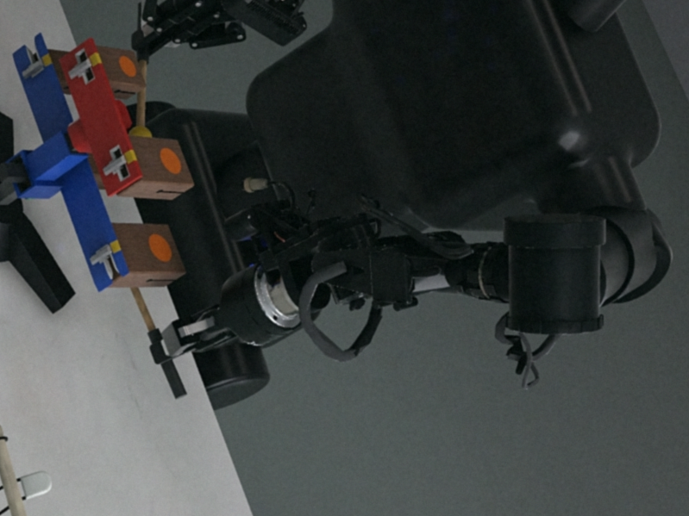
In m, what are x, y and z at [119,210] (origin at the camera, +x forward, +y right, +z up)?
(2.288, -0.246, 0.052)

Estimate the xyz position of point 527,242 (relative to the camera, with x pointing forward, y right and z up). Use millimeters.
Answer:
(1800, 157, 13)

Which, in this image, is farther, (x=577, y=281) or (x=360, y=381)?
(x=360, y=381)

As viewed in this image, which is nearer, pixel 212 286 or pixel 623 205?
pixel 623 205

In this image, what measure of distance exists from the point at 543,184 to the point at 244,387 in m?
0.501

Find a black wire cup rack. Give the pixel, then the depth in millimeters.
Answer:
(39,482), 1780 millimeters

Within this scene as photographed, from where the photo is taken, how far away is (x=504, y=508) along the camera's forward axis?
3990 millimetres

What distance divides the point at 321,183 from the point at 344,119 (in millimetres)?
74

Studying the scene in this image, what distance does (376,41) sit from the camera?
2.135 m

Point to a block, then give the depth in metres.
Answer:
(168,173), 2.011 metres

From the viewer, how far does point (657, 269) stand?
2.058m

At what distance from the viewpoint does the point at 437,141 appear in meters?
2.088

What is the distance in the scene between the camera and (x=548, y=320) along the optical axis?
5.921 ft

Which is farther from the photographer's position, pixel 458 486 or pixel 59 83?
pixel 458 486

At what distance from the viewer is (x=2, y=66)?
2.250m

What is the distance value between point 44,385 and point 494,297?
48.7 cm

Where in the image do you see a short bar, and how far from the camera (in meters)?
(101, 138), 1.990 meters

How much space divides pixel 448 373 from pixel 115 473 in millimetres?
2015

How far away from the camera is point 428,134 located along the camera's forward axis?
2095 millimetres

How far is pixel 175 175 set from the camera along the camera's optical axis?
2.019 meters

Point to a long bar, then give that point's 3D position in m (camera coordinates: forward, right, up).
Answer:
(51, 157), at (2.035, -0.285, 0.098)
